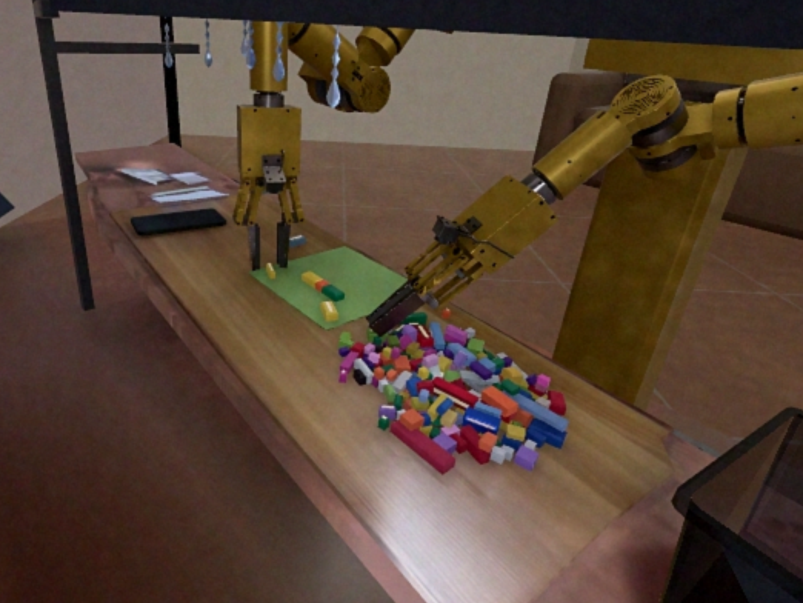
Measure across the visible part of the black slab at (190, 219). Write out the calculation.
True size ≈ 15.8 cm
Endpoints: (134, 226), (223, 216)
Size in pixels = √((223 - 134)² + (226 - 216)²) = 90 px
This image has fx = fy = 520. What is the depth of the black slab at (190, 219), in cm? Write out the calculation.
Distance = focal length · true size / size in pixels = 520 · 15.8 / 90 = 91.3 cm
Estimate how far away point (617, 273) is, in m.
0.902
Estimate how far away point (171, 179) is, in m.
1.205
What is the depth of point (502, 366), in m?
0.588
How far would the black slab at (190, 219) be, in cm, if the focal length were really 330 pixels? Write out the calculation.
Distance = focal length · true size / size in pixels = 330 · 15.8 / 90 = 57.9 cm
